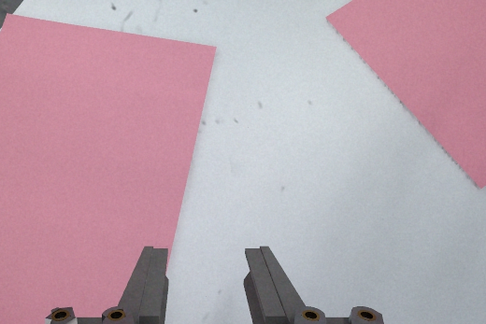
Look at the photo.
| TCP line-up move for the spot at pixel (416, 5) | 0.214 meters right, 0.158 meters up |
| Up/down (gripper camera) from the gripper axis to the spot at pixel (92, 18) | up |
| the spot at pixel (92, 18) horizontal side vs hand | left |
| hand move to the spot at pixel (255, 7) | 0.056 meters right, 0.157 meters up, 0.236 meters forward |
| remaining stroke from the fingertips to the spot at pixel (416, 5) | 0.233 meters |
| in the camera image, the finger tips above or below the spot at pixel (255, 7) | below |
